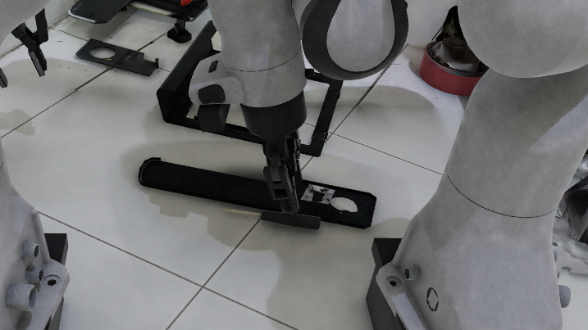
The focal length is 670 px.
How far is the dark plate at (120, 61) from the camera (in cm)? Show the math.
Actual size ≈ 14.4 cm
Opposite edges: (82, 47), (159, 67)
Size in the image = √((159 − 82)² + (67 − 47)²) = 80 px
Depth = focal length × actual size / size in the image = 670 × 14.4 / 80 = 120.6 cm
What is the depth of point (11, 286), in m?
0.56
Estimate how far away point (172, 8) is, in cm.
125.4
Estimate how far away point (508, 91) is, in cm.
56.0
